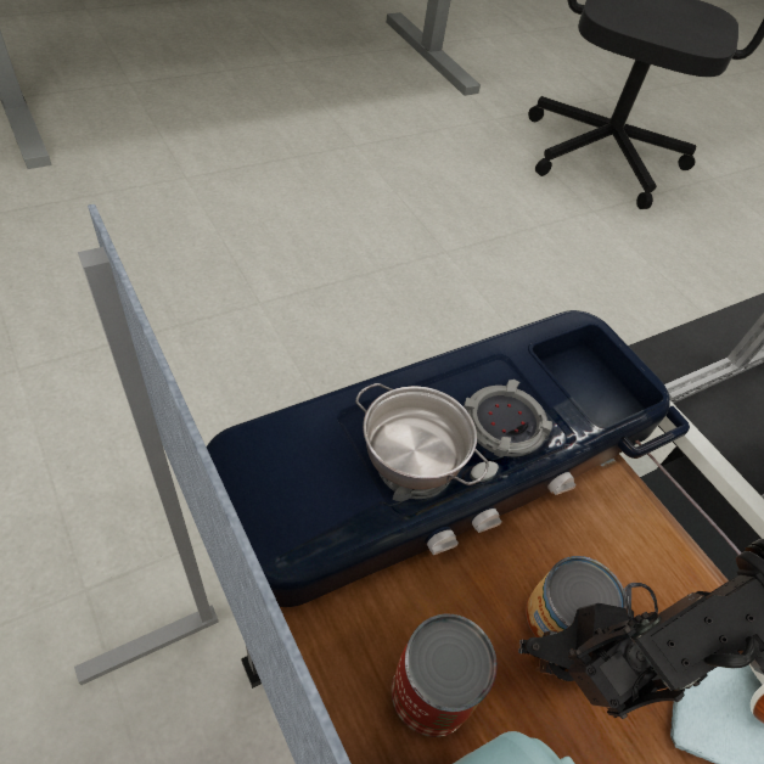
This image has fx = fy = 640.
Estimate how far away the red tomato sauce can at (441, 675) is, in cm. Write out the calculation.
True span ≈ 6.4 cm
Opposite edges: (401, 655), (485, 697)
Apparent span = √((485 − 401)² + (697 − 655)²) = 94 px
Depth = focal length × true span / apparent span = 640 × 6.4 / 94 = 43.6 cm
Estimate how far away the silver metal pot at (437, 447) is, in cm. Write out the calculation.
True span ≈ 10.0 cm
Opposite edges: (365, 439), (475, 429)
Apparent span = √((475 − 365)² + (439 − 429)²) = 110 px
Depth = focal length × true span / apparent span = 640 × 10.0 / 110 = 58.2 cm
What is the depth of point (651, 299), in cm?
193.4
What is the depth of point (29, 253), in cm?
172.6
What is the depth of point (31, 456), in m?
1.37
